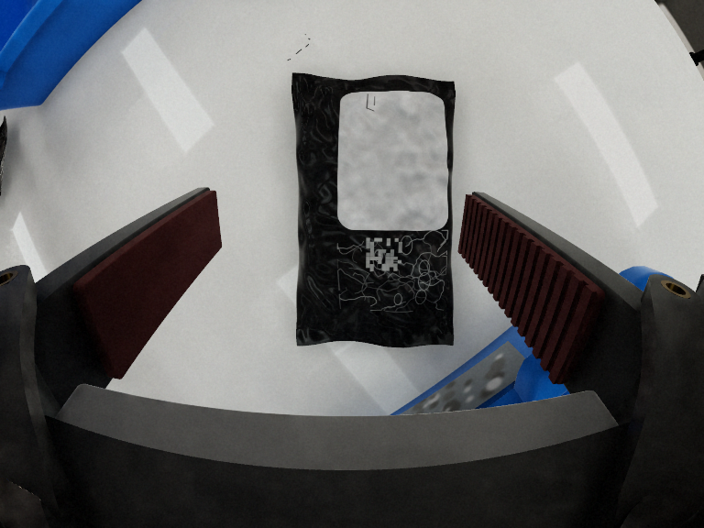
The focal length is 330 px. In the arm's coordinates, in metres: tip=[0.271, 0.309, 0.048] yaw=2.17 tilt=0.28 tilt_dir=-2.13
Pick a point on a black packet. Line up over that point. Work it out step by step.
Black packet: pixel (387, 291)
Where the gripper would land: (346, 208)
Offset right in the picture ≈ 0.019 m
Offset up in the picture ≈ -0.037 m
Picture right, in the arm's axes = (cos(yaw), sin(yaw)) = (cos(2.17), sin(2.17)) = (-0.564, 0.826)
Picture up, in the arm's axes = (-sin(yaw), cos(yaw)) = (-0.826, -0.564)
Move = offset right * picture right + offset up * picture up = 0.019 * (-0.564, 0.826) + (-0.037) * (-0.826, -0.564) = (0.020, 0.037) m
Target = tip + move = (0.271, 0.309) + (0.020, 0.037) = (0.291, 0.346) m
Distance to move = sqrt(0.020^2 + 0.037^2) = 0.042 m
Lined up to begin with (within 0.02 m)? 0.042 >= 0.02, so no
